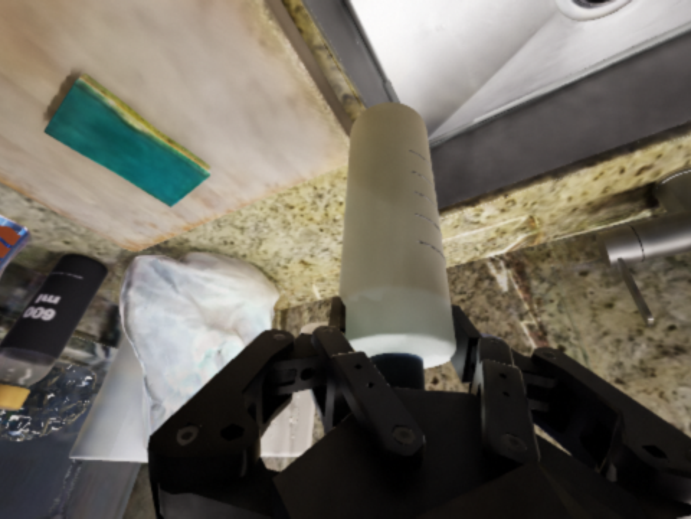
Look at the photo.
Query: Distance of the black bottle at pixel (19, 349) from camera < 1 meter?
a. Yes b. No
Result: a
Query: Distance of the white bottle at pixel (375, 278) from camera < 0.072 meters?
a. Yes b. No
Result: b
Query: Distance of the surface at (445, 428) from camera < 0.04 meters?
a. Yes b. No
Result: b
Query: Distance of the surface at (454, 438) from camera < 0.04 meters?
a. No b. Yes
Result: a
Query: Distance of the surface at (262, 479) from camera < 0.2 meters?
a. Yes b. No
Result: a
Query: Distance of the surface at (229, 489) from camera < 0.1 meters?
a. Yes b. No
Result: a
